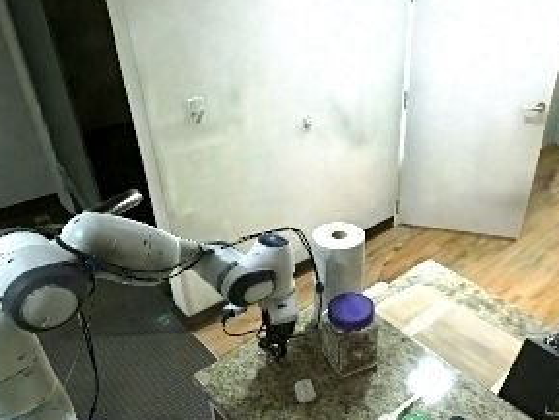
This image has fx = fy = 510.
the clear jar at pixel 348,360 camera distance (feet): 4.0
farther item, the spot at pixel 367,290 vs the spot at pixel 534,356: spot at pixel 367,290
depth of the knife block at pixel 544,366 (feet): 3.7
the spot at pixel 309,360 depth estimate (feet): 4.3
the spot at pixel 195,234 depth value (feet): 8.7
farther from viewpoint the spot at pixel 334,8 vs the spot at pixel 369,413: spot at pixel 334,8
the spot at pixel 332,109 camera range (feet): 9.5
